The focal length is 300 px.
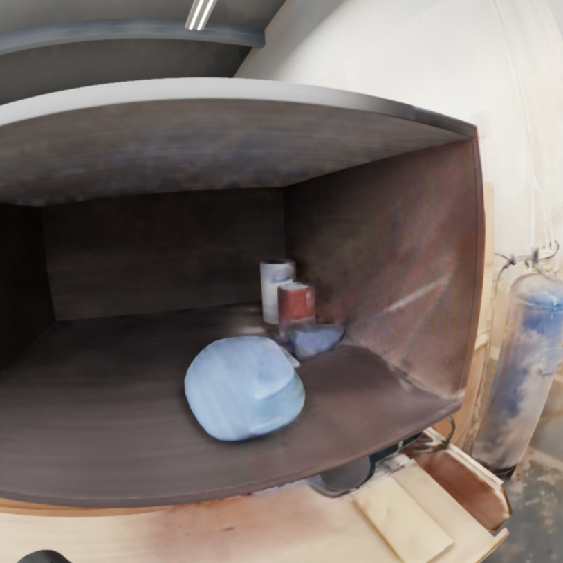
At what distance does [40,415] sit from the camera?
252 mm

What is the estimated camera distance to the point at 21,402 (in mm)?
266

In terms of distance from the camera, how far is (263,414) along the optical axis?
26.2 cm

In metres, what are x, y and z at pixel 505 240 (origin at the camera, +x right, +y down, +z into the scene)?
(1.088, -0.180, 1.179)

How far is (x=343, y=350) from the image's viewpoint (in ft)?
1.463

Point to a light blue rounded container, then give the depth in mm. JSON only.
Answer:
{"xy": [237, 382], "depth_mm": 291}

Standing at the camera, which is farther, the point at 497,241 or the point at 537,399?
the point at 497,241

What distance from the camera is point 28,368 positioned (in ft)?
1.146

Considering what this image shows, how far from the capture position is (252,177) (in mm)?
505

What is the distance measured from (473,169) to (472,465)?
560 millimetres

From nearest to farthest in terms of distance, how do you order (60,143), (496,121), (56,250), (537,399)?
1. (60,143)
2. (56,250)
3. (537,399)
4. (496,121)

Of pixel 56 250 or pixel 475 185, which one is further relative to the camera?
pixel 56 250

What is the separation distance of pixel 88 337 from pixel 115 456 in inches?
14.08

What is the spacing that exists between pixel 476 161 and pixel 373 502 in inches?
23.62

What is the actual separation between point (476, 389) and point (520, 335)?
30.0 cm

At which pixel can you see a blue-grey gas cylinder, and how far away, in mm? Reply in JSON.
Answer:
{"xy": [517, 390], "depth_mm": 805}

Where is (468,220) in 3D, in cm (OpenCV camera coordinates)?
(17.9, -5.5, 24.6)

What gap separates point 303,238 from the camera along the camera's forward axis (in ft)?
2.079

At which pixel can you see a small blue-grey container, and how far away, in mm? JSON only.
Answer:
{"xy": [305, 347], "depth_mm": 430}

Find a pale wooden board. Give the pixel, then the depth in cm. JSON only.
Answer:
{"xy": [391, 512], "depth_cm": 43.7}

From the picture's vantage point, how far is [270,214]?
710 millimetres
